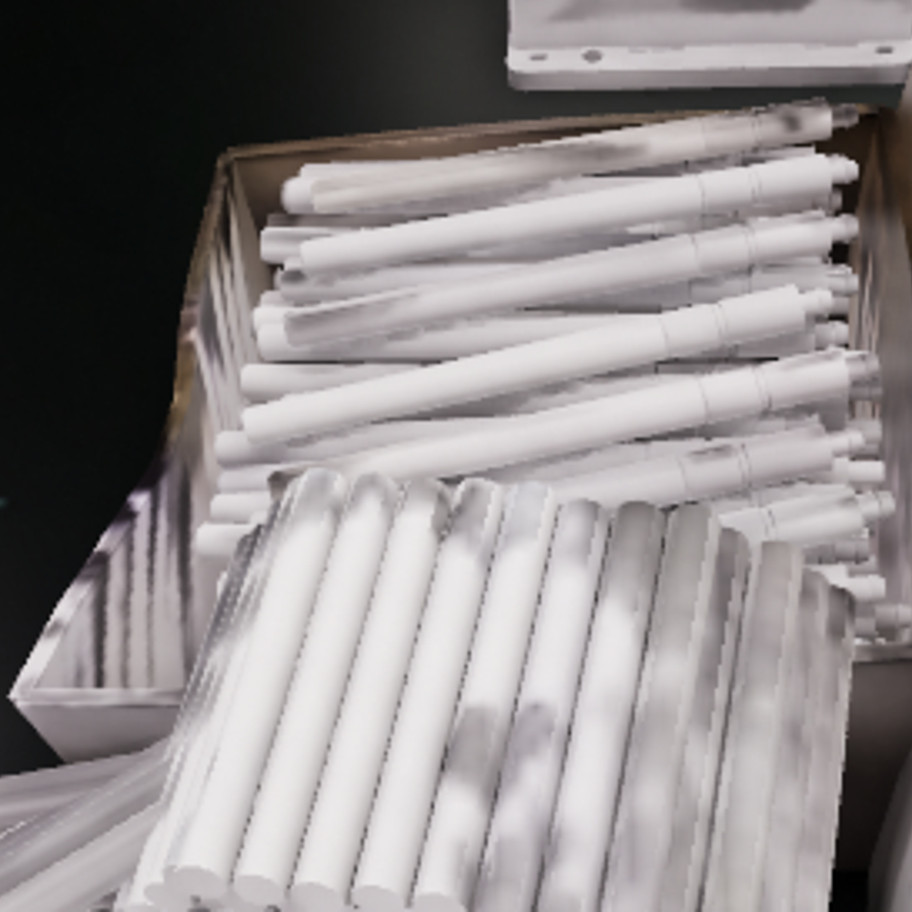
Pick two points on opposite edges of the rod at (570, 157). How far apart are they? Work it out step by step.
True size ≈ 15.2 cm
Edge pixels: (314, 197), (858, 113)
Size in pixels = √((858 - 314)² + (197 - 113)²) = 550 px
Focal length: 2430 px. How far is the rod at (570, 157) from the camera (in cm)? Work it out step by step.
Distance = focal length × true size / size in pixels = 2430 × 15.2 / 550 = 67.2 cm
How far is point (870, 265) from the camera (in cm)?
67.0
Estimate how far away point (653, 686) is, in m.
0.452
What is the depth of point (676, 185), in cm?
65.6
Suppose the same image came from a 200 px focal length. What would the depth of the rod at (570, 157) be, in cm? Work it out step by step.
Distance = focal length × true size / size in pixels = 200 × 15.2 / 550 = 5.5 cm
